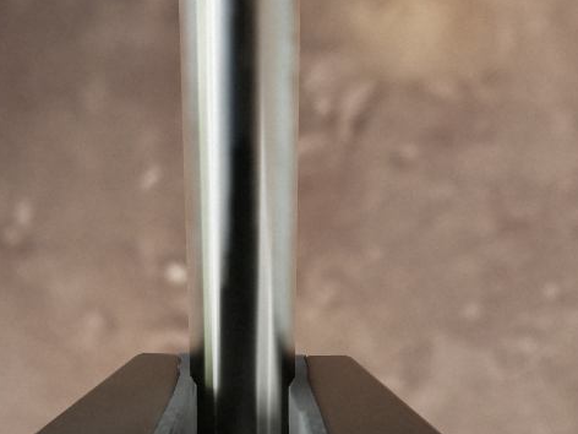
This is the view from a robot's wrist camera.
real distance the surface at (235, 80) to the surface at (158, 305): 12.3 cm
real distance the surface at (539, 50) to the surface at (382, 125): 2.7 cm
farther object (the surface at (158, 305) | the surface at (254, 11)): the surface at (158, 305)
